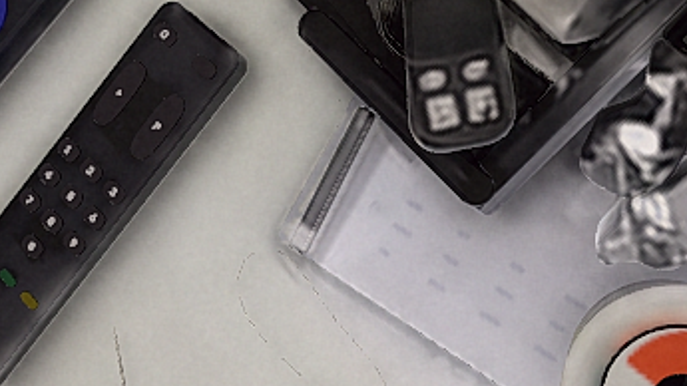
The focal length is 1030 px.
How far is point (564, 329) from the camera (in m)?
0.293
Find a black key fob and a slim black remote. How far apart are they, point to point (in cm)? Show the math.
Black key fob: at (472, 96), depth ≈ 26.6 cm
Slim black remote: at (56, 223), depth ≈ 33.2 cm
Offset across the image ≈ 12.8 cm
Depth offset = 33.2 - 26.6 = 6.6 cm
Straight-line distance = √(offset across the image² + depth offset²) = √(12.8² + 6.6²) = 14.4 cm
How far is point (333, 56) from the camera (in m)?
0.299
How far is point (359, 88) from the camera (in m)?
0.295
